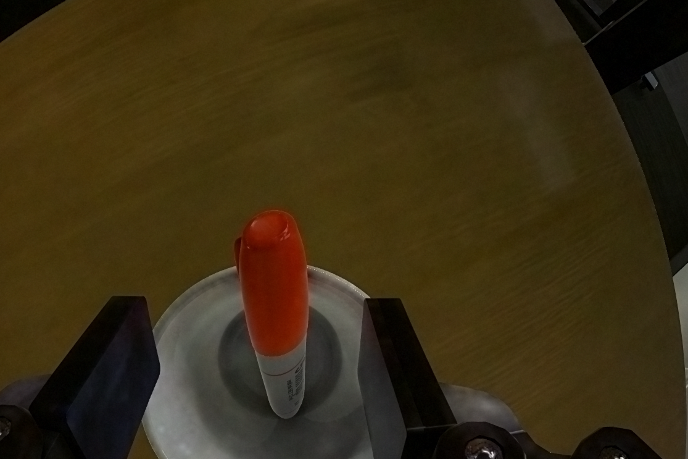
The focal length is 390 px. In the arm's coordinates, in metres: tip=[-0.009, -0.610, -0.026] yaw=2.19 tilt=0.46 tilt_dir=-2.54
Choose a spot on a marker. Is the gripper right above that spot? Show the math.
Marker: at (289, 389)
Going straight down, the gripper lands at: (261, 320)
Offset right in the image ≈ 0.008 m
Offset up in the image ≈ -0.034 m
Image right, in the arm's axes = (cos(yaw), sin(yaw)) = (cos(2.19), sin(2.19)) = (-0.580, 0.814)
Image up, in the arm's axes = (-sin(yaw), cos(yaw)) = (-0.814, -0.580)
Move = offset right × image right + offset up × image up = 0.008 × (-0.580, 0.814) + (-0.034) × (-0.814, -0.580) = (0.023, 0.026) m
Target = tip + move = (-0.009, -0.610) + (0.023, 0.026) = (0.014, -0.584) m
Length of the move = √(0.023² + 0.026²) = 0.035 m
Lined up (within 0.02 m)? 0.035 ≥ 0.02, so no
